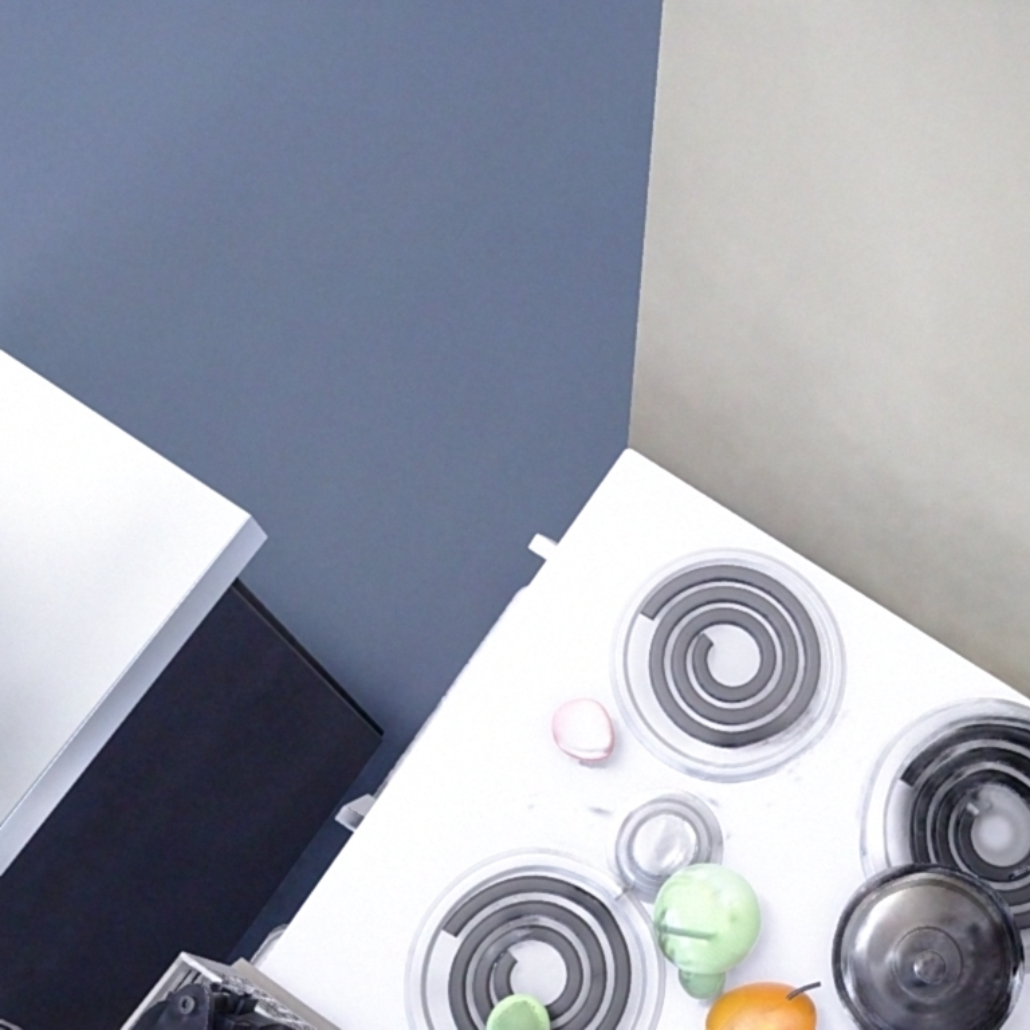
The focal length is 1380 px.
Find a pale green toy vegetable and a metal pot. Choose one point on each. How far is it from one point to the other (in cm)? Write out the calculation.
Pale green toy vegetable: pixel (690, 927), depth ≈ 65.6 cm
Metal pot: pixel (1015, 935), depth ≈ 65.9 cm
Difference across the image ≈ 15.6 cm
Depth difference = 65.9 - 65.6 = 0.3 cm
Distance = sqrt(difference across the image^2 + depth difference^2) = sqrt(15.6^2 + 0.3^2) = 15.6 cm
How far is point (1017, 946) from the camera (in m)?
0.661
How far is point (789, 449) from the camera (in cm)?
65.0
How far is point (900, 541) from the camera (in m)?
0.667
